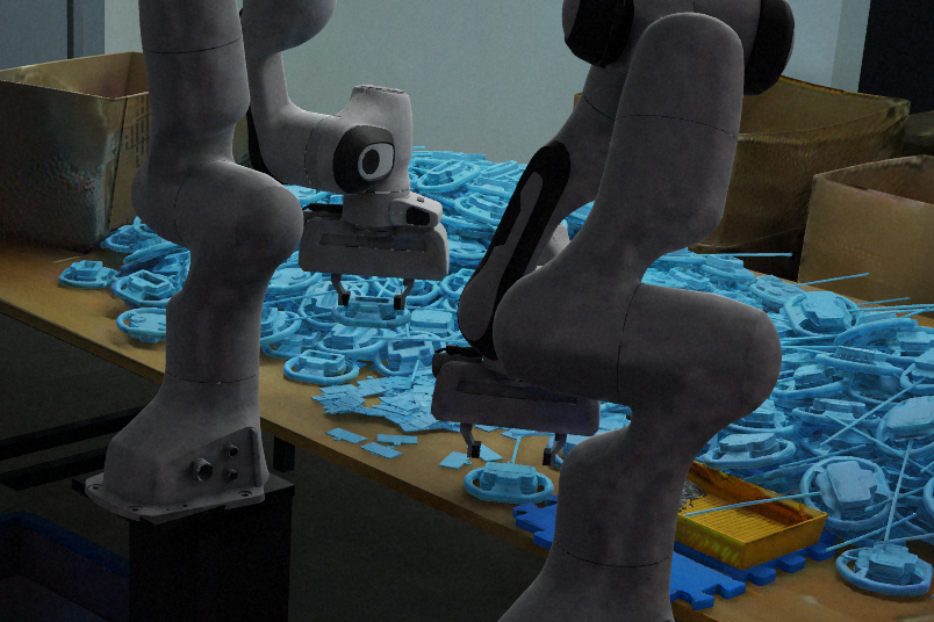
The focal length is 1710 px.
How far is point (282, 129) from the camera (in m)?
2.17
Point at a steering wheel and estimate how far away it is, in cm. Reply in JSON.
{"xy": [905, 570], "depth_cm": 186.1}
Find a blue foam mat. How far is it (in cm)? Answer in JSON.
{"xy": [694, 583], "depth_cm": 182.7}
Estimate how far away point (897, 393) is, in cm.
204.9
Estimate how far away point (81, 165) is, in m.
2.96
